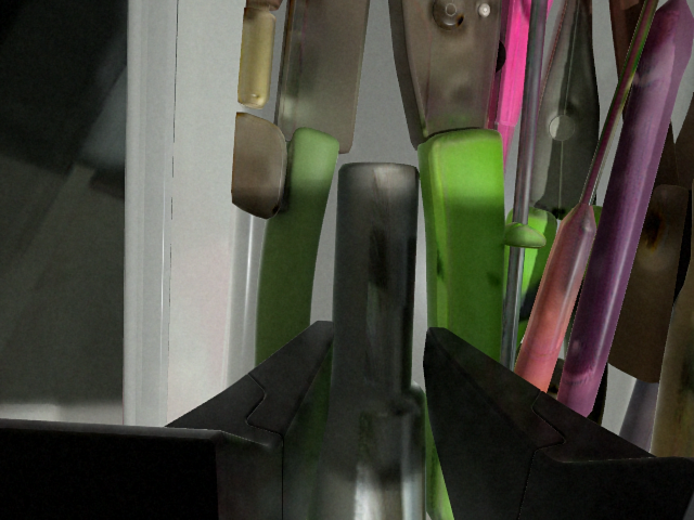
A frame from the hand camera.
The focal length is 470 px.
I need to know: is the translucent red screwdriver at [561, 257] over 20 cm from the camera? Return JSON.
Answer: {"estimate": false}
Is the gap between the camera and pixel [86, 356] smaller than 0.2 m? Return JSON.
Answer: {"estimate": true}
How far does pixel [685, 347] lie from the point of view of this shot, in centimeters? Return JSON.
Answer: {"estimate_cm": 11.6}
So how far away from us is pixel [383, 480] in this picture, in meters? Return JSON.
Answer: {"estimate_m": 0.111}
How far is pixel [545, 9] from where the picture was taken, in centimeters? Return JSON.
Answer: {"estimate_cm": 11.3}
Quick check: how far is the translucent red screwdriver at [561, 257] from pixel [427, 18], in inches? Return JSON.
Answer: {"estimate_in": 2.6}
